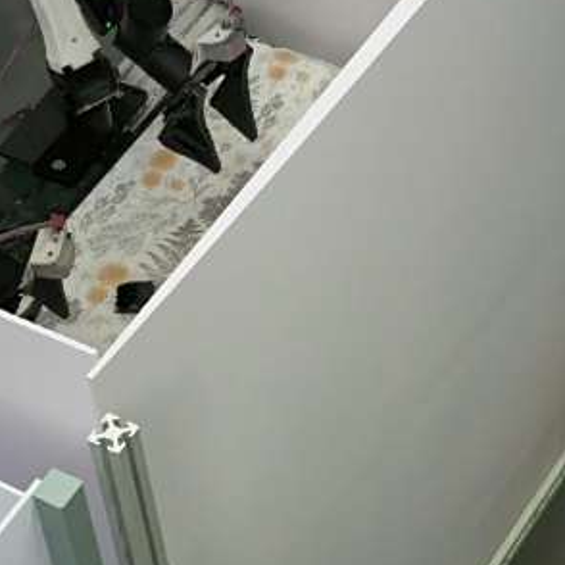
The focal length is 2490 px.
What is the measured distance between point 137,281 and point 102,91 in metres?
0.28

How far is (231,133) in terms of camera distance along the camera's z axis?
3454 mm

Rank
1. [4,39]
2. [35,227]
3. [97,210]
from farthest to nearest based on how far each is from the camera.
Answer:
[4,39]
[97,210]
[35,227]

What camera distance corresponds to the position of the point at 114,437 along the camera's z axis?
6.462 ft

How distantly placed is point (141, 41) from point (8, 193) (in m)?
0.26

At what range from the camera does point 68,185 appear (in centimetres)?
341.2

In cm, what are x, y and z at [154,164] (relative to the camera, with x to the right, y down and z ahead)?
(-17.6, -16.3, 342.8)

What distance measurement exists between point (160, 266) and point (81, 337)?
152 mm

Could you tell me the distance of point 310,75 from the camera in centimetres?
351.5

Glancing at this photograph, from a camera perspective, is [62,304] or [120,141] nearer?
[62,304]

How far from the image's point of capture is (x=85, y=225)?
336.3 centimetres

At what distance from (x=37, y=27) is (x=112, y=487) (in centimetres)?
172.2

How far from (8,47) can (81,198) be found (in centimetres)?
33.1

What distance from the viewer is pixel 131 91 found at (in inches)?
138.40

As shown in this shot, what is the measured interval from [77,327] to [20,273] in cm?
31.1

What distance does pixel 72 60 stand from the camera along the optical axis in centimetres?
333.4

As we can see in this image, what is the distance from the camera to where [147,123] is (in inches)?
137.66

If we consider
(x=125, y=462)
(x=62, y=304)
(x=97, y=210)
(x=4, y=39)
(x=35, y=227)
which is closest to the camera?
(x=125, y=462)

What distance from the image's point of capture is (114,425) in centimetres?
198.8

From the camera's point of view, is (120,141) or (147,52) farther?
(120,141)

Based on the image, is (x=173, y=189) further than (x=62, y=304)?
Yes

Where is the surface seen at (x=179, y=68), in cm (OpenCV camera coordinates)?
(-12.6, -26.3, 305.4)

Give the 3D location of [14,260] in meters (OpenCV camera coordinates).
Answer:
(-0.318, -0.026, 2.954)
